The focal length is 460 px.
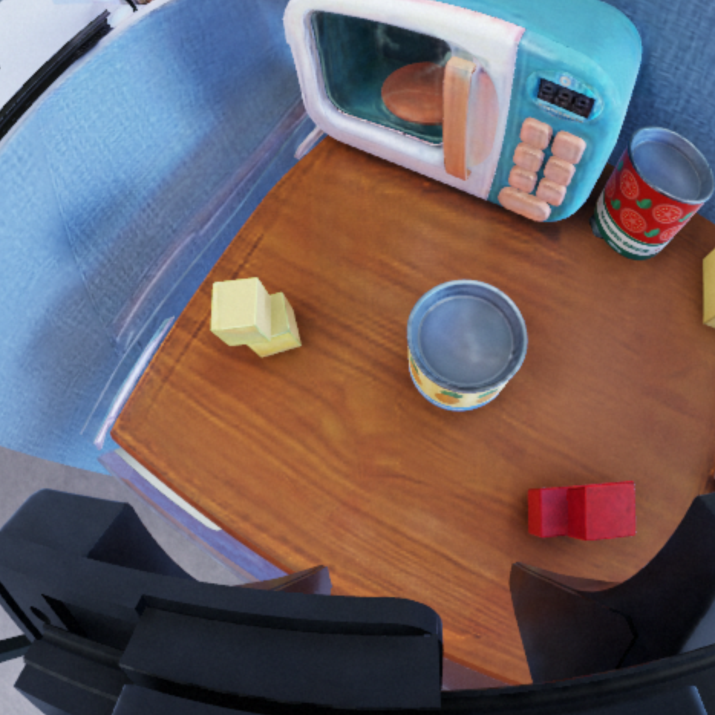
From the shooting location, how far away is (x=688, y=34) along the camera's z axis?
18.4cm

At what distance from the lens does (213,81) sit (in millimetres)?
389

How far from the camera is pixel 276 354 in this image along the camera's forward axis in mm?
309

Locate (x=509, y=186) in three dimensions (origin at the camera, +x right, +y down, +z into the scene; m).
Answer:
(0.102, -0.119, 0.287)

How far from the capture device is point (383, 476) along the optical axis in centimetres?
27.8

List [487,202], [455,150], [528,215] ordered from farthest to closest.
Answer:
1. [487,202]
2. [528,215]
3. [455,150]

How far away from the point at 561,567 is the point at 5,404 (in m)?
0.498

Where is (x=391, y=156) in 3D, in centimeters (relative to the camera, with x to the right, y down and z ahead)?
(2.3, -15.5, 33.1)

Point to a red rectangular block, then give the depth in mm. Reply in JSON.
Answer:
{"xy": [539, 522], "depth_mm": 232}

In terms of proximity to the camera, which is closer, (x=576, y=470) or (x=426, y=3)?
(x=426, y=3)

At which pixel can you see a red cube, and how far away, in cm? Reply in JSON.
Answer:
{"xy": [593, 502], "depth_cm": 20.2}

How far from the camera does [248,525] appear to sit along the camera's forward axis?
0.914 feet

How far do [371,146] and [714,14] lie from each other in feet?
0.882

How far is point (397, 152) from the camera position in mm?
321

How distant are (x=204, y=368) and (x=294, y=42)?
0.235m

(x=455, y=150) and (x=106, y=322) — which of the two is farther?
(x=106, y=322)

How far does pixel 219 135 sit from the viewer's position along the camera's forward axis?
43.8 centimetres

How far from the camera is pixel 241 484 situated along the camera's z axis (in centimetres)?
28.7

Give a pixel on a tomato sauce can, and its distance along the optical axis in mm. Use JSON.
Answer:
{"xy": [674, 181], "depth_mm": 236}

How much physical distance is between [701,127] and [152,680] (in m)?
0.392
